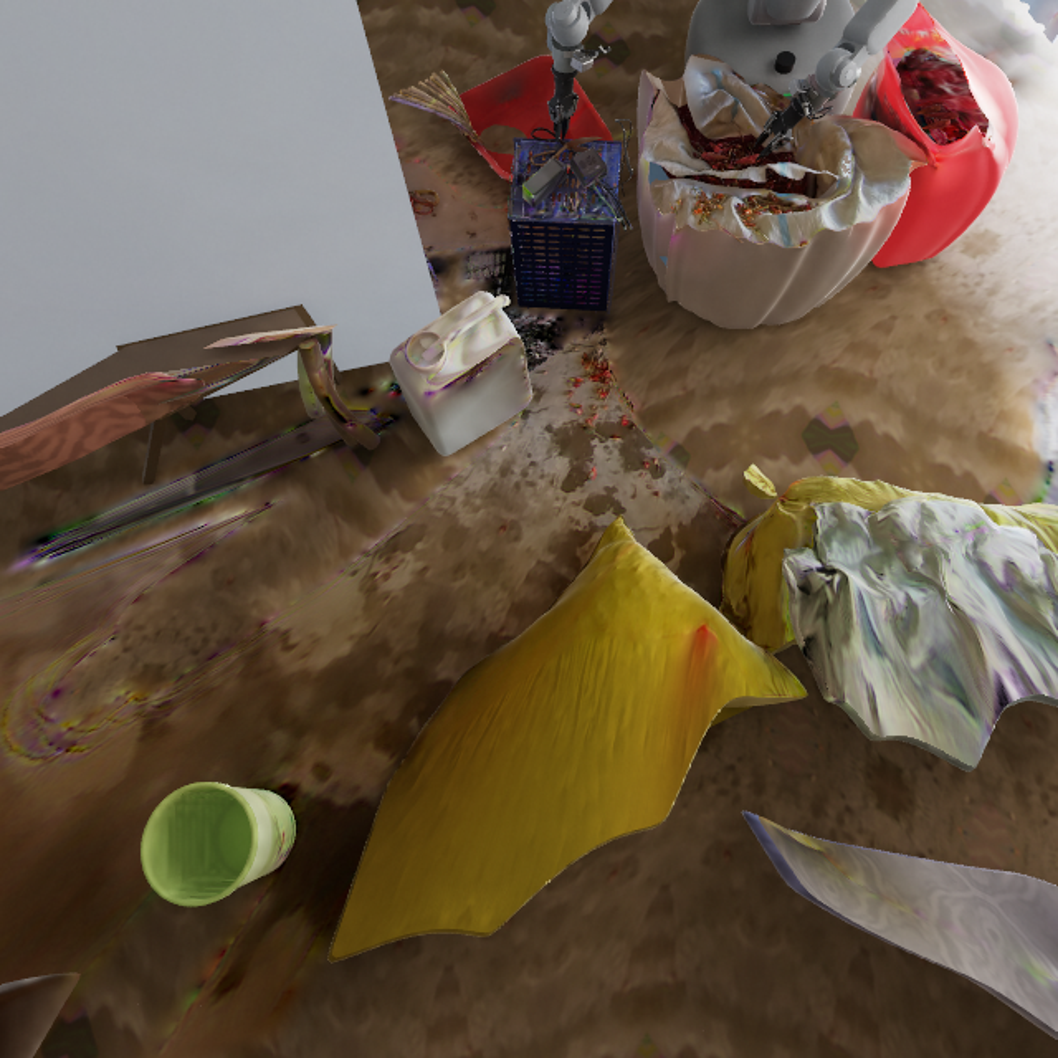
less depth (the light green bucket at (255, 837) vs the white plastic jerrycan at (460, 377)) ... the light green bucket
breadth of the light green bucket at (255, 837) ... 0.26 m
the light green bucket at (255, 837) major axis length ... 0.39 m
